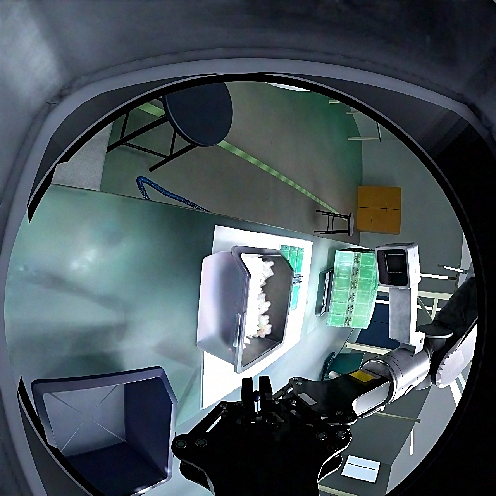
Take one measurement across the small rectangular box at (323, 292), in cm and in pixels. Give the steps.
True size ≈ 16.1 cm
Opposite edges: (321, 315), (327, 268)
Apparent size = √((327 − 321)² + (315 − 268)²) = 47 px
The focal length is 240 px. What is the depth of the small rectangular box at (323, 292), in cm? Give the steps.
Depth = focal length × true size ÷ apparent size = 240 × 16.1 ÷ 47 = 82.2 cm
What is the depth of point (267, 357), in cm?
50.6
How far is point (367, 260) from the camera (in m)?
0.768
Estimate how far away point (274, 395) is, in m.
0.192
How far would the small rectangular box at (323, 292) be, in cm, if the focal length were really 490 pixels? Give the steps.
Depth = focal length × true size ÷ apparent size = 490 × 16.1 ÷ 47 = 167.9 cm
